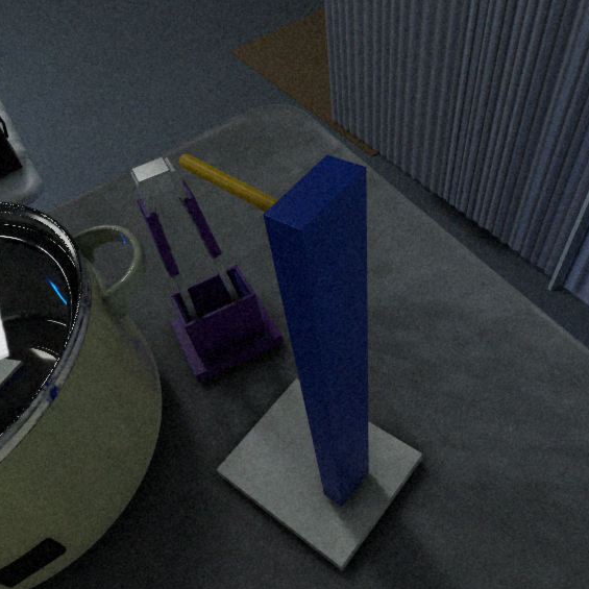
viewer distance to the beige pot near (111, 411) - 0.277 meters
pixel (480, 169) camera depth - 1.435 meters
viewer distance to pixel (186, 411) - 0.375 meters
